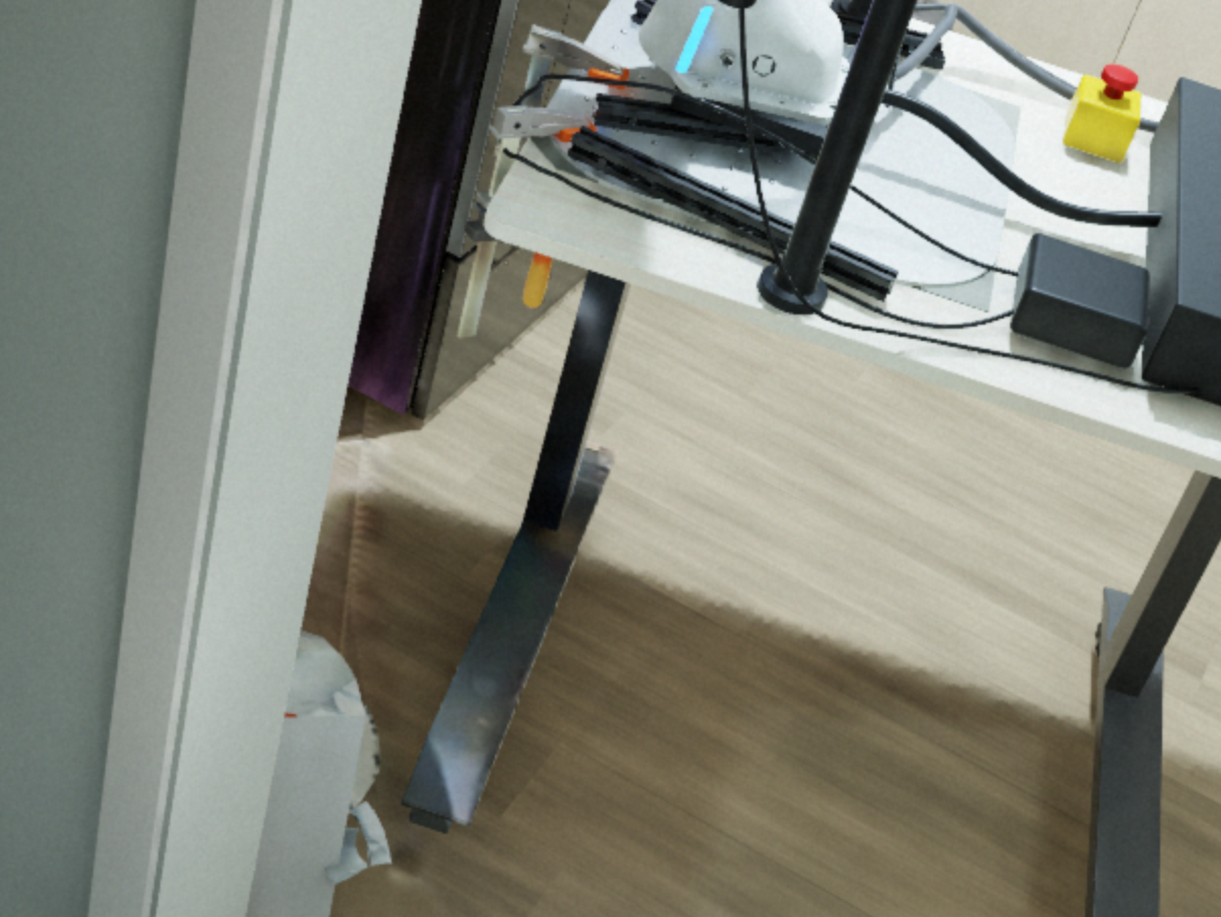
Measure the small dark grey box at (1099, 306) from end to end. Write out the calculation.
Actual span ~ 13.0 cm
Edge pixels: (1016, 279), (1147, 323)
Apparent span = sqrt((1147 - 1016)**2 + (323 - 279)**2) = 138 px
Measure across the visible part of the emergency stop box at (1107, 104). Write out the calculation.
Actual span ~ 9.9 cm
Edge pixels: (1091, 153), (1120, 65)
Apparent span = sqrt((1120 - 1091)**2 + (153 - 65)**2) = 93 px
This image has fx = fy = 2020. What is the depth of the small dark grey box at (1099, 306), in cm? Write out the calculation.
Depth = focal length * actual span / apparent span = 2020 * 13.0 / 138 = 190.3 cm
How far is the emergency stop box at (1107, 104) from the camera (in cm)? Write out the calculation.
Depth = focal length * actual span / apparent span = 2020 * 9.9 / 93 = 215.0 cm
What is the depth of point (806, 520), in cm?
283.6
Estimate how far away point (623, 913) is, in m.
2.226
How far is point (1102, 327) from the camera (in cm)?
185.1
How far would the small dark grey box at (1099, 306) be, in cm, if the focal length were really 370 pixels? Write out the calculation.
Depth = focal length * actual span / apparent span = 370 * 13.0 / 138 = 34.9 cm
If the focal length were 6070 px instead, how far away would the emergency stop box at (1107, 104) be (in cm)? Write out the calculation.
Depth = focal length * actual span / apparent span = 6070 * 9.9 / 93 = 646.2 cm
